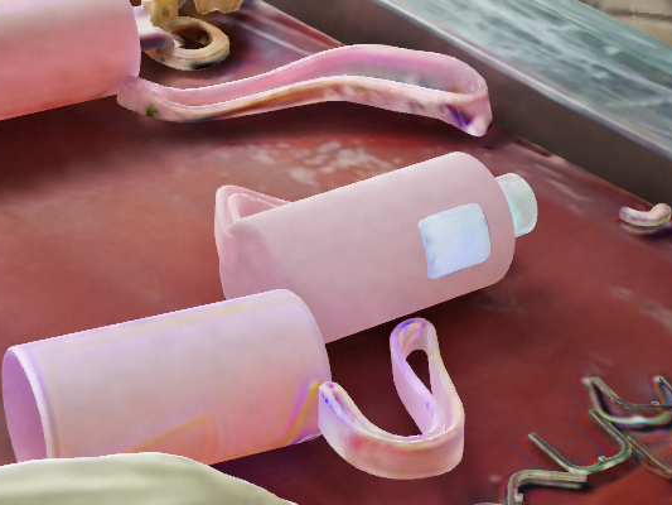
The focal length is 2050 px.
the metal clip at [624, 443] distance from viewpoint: 427 millimeters
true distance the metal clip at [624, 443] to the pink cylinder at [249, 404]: 83 millimeters
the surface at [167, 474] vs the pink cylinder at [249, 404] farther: the pink cylinder at [249, 404]
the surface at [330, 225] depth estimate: 435 millimeters
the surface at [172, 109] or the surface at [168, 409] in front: the surface at [168, 409]
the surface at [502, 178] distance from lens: 469 millimeters
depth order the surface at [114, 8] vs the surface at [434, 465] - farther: the surface at [114, 8]
